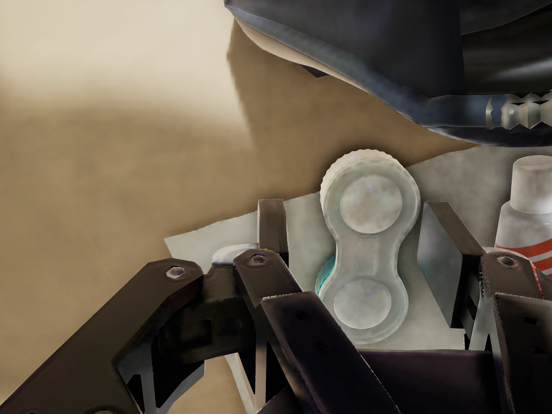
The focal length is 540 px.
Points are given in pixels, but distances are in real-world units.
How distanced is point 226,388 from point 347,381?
145 mm

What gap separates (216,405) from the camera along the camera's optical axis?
0.220 m

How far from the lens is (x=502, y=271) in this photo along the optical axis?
0.122m

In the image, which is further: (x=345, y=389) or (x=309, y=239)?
(x=309, y=239)

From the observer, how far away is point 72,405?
82mm

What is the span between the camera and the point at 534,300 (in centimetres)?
10.5

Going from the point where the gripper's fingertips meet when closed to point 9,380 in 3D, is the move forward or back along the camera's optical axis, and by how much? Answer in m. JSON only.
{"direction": "forward", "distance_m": 0.041}

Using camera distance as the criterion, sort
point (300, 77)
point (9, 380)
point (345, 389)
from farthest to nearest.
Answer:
1. point (9, 380)
2. point (300, 77)
3. point (345, 389)

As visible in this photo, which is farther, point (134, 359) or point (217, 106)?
point (217, 106)

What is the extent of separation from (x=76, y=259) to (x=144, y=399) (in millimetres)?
103

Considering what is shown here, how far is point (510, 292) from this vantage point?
114mm

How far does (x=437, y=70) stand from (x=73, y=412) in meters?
0.070

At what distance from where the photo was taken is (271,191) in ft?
0.605

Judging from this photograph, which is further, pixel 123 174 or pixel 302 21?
pixel 123 174

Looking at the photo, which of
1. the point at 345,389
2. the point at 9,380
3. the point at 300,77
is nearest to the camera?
the point at 345,389

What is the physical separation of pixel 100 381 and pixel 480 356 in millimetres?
67

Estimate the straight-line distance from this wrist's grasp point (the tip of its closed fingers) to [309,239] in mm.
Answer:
20

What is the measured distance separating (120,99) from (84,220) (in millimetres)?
46

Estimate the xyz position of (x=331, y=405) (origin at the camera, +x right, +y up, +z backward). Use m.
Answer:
(0.008, -0.028, -0.077)

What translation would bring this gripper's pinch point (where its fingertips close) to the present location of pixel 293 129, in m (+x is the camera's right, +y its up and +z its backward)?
(-0.018, 0.031, -0.002)

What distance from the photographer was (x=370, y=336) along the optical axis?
189 millimetres

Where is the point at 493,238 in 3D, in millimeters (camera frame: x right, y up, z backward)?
(74, -11, -189)

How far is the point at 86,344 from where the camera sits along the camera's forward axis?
9.5cm

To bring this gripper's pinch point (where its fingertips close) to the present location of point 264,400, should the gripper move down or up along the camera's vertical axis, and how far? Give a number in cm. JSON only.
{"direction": "down", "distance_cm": 3.2}

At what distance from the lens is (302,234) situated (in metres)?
0.188

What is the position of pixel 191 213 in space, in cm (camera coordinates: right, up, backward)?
(-3.0, -0.2, -18.7)

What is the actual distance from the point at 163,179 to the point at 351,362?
11.3 centimetres
